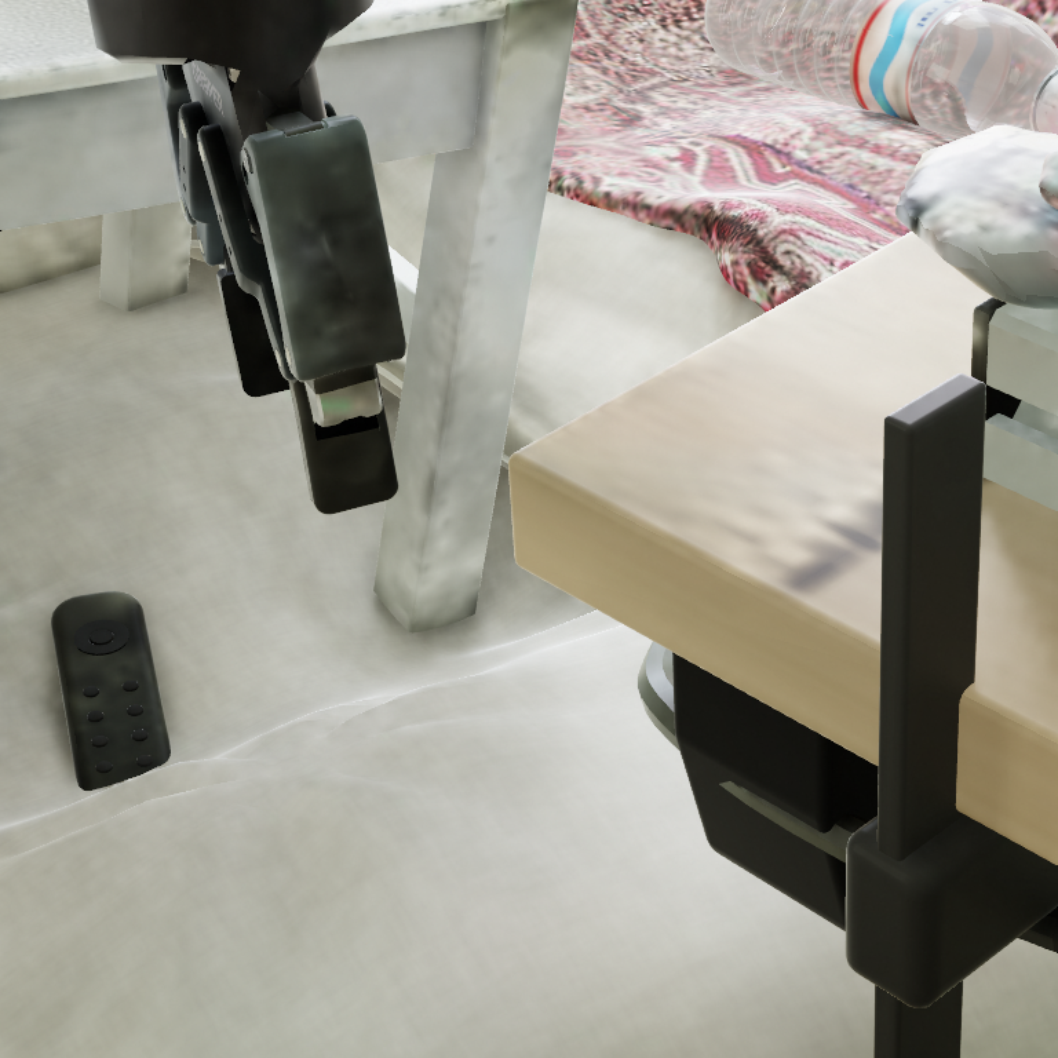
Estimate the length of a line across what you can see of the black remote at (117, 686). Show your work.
Real size ~ 3.5 cm
Edges: (62, 696), (158, 680)
Size in pixels = sqrt((158 - 62)**2 + (696 - 680)**2) = 97 px
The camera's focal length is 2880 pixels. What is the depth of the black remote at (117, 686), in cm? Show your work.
Depth = focal length * real size / size in pixels = 2880 * 3.5 / 97 = 103.9 cm
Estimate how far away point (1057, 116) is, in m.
1.175
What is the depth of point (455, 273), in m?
1.033
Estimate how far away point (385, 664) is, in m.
1.079
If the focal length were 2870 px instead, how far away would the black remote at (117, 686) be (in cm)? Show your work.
Depth = focal length * real size / size in pixels = 2870 * 3.5 / 97 = 103.6 cm
